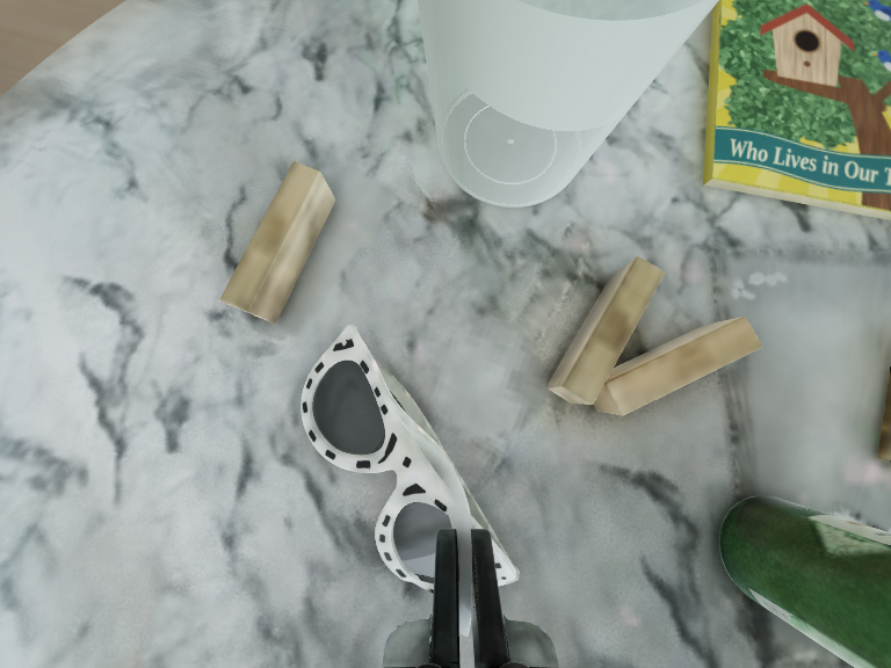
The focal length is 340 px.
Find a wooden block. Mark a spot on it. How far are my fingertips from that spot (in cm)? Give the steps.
Where the fingertips would meet: at (462, 546), depth ~ 11.9 cm
Wooden block: at (277, 230), depth ~ 15.9 cm
Forward = object depth - fingertip depth = 15.9 - 11.9 = 4.0 cm
Right of the fingertips ~ -8.5 cm
Down from the fingertips ~ -12.4 cm
Distance = sqrt(forward**2 + right**2 + down**2) = sqrt(4.0**2 + (-8.5)**2 + (-12.4)**2) = 15.6 cm
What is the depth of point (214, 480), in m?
0.164
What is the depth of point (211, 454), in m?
0.166
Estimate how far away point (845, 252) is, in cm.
18.8
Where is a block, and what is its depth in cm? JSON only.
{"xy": [718, 336], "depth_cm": 15.3}
